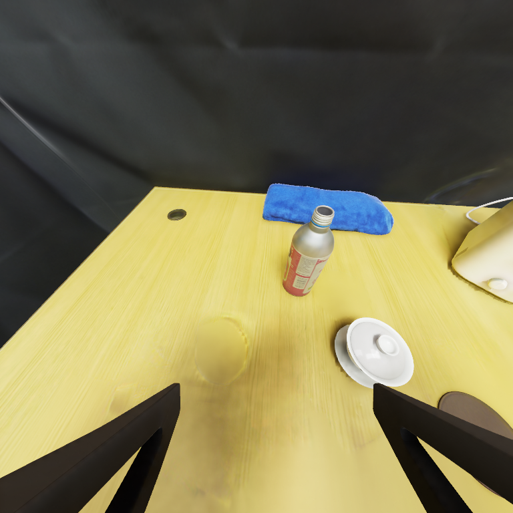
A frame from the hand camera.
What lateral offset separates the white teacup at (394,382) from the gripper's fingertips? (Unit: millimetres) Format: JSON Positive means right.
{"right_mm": 171}

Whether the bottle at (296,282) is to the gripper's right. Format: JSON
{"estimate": true}

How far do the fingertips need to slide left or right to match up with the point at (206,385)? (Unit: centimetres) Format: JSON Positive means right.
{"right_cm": -8.9}

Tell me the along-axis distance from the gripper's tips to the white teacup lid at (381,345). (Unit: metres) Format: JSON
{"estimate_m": 0.148}

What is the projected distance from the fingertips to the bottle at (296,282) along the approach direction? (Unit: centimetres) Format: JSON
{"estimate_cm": 23.5}

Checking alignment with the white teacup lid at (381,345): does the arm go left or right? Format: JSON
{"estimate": "right"}

